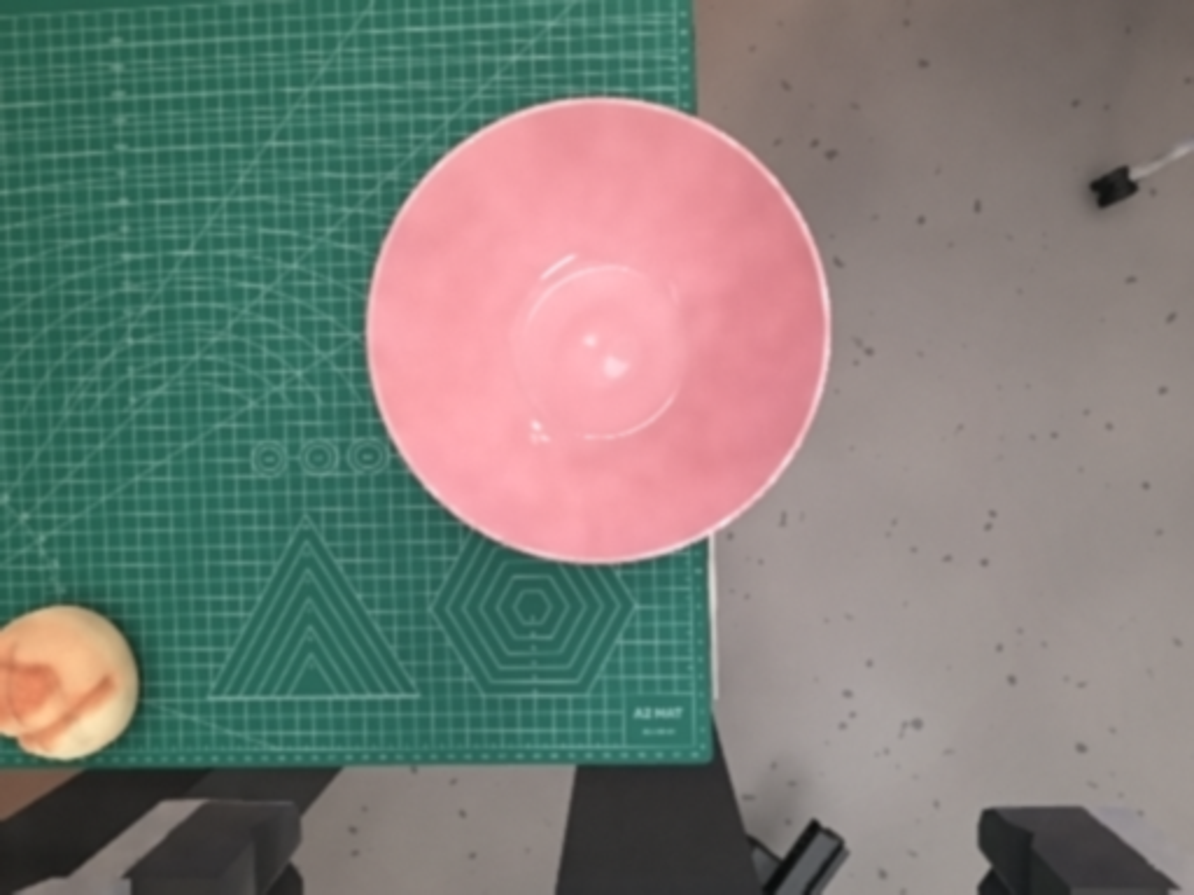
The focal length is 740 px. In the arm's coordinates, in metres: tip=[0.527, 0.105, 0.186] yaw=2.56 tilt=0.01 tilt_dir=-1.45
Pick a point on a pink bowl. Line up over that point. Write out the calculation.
Pink bowl: pixel (600, 360)
Going straight down, the gripper lands at: (633, 535)
Offset right in the image ~ -0.016 m
Offset up in the image ~ 0.088 m
Image right, in the arm's axes = (cos(yaw), sin(yaw)) = (cos(2.56), sin(2.56)) = (-0.836, 0.549)
Image up, in the arm's axes = (-sin(yaw), cos(yaw)) = (-0.549, -0.836)
Move = offset right * image right + offset up * image up = -0.016 * (-0.836, 0.549) + 0.088 * (-0.549, -0.836) = (-0.035, -0.082) m
Goal = tip + move = (0.527, 0.105) + (-0.035, -0.082) = (0.492, 0.023) m
Length of the move = sqrt((-0.035)**2 + (-0.082)**2) = 0.089 m
Already lined up (within 0.02 m)? 0.089 >= 0.02, so no
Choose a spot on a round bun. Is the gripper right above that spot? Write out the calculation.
Round bun: pixel (47, 637)
Going straight down, the gripper lands at: (633, 535)
Offset right in the image ~ -0.316 m
Offset up in the image ~ -0.058 m
Image right, in the arm's axes = (cos(yaw), sin(yaw)) = (cos(2.56), sin(2.56)) = (-0.836, 0.549)
Image up, in the arm's axes = (-sin(yaw), cos(yaw)) = (-0.549, -0.836)
Move = offset right * image right + offset up * image up = -0.316 * (-0.836, 0.549) + (-0.058) * (-0.549, -0.836) = (0.296, -0.125) m
Goal = tip + move = (0.527, 0.105) + (0.296, -0.125) = (0.823, -0.020) m
Length of the move = sqrt(0.296**2 + (-0.125)**2) = 0.321 m
Lined up (within 0.02 m)? 0.321 >= 0.02, so no
